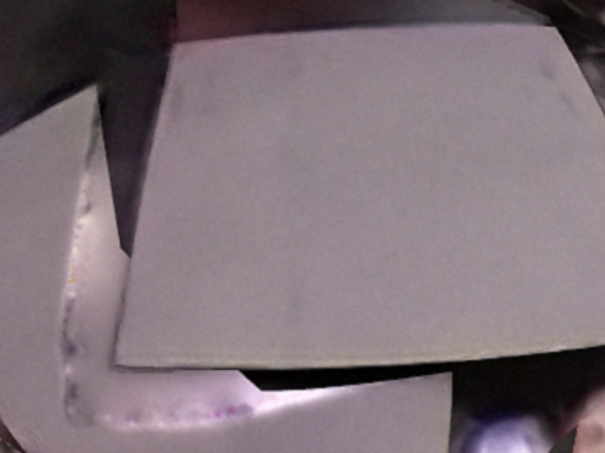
**Tell me how far it is between the grey board seen at (333, 161) and the grey card seen at (280, 448).**
Measured in 3D, the distance from the grey board seen at (333, 161) to the grey card seen at (280, 448) is 12.0cm.

**Camera-to-spot at (602, 448) range?**
The camera sees the spot at (602, 448) at a depth of 18.0cm.

**Need to know the nearer one: the spot at (521, 336) or the grey board seen at (333, 161).**
Comparing how far the spot at (521, 336) and the grey board seen at (333, 161) are from the camera, the nearer is the spot at (521, 336).

**Checking: how far is the spot at (404, 428) from my camera right now?**
The distance from the camera to the spot at (404, 428) is 17.0cm.

**am i right that the spot at (120, 233) is further from camera than the grey card seen at (280, 448)
(Y/N)**
Y

